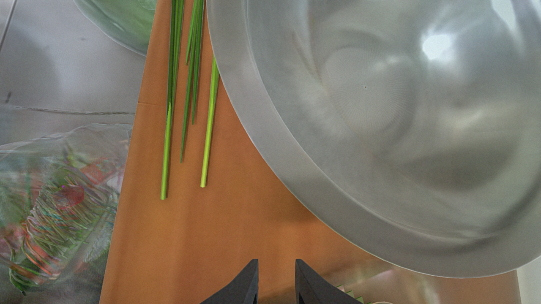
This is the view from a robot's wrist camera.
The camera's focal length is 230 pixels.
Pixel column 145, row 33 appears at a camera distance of 45.1 centimeters.
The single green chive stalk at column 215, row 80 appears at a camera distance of 22.3 centimeters.
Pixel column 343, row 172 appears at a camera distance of 23.9 centimeters.
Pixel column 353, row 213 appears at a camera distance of 13.1 centimeters.
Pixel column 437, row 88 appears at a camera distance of 29.3 centimeters.
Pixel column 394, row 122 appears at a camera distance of 26.7 centimeters.
